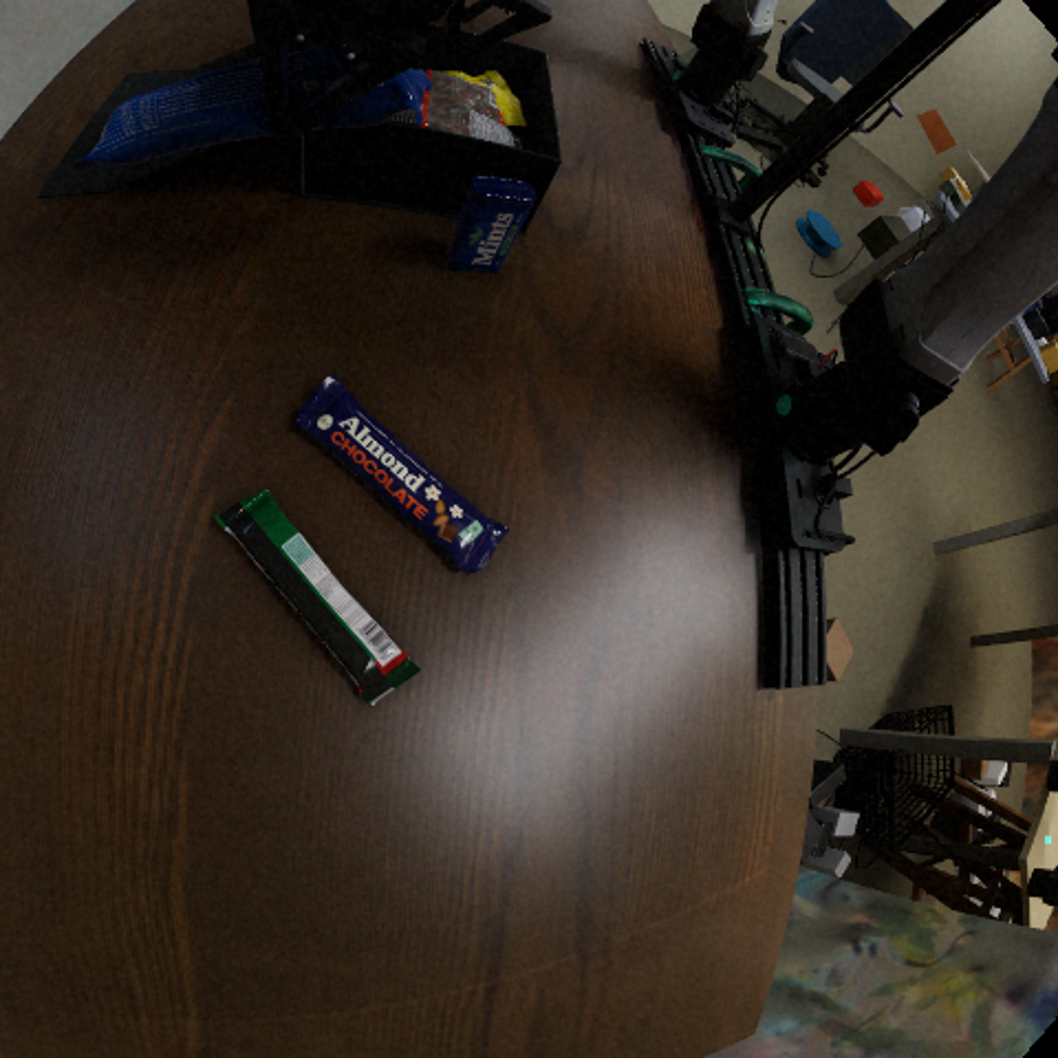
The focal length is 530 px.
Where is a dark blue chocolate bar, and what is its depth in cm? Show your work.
Pixel: (406, 474)
Opposite edges: (311, 397), (491, 556)
Size in pixels = √((491 - 311)² + (556 - 397)²) = 240 px
Actual size ≈ 14.1 cm
Depth = focal length · actual size / size in pixels = 530 · 14.1 / 240 = 31.1 cm
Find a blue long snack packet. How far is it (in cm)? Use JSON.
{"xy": [181, 111], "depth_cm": 16.5}
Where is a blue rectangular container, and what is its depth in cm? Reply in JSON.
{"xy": [497, 197], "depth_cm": 28.3}
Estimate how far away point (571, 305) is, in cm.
37.4
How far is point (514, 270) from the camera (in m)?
0.369
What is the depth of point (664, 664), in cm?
32.8
